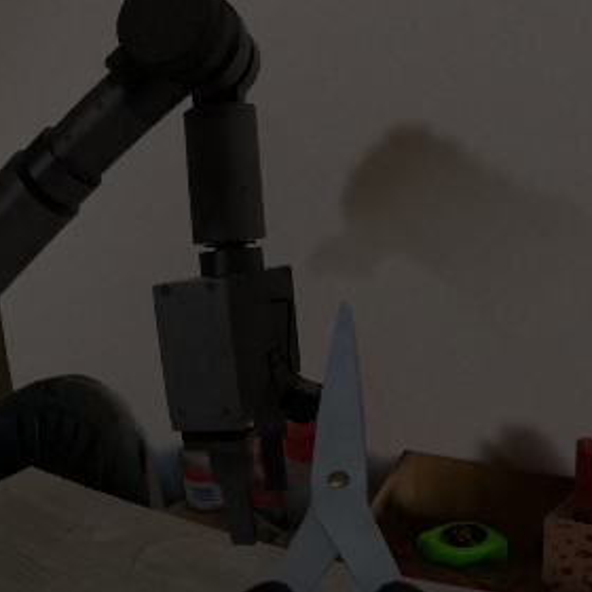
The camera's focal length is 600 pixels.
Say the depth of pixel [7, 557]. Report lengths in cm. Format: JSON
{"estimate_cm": 43.4}
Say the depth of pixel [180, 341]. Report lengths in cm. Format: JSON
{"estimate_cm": 32.1}
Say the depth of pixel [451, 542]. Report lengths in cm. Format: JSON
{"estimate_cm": 44.3}
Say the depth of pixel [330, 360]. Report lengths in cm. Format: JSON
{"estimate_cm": 19.5}
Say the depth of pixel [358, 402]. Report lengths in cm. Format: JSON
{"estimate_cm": 17.7}
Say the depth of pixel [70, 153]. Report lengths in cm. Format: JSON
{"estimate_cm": 34.0}
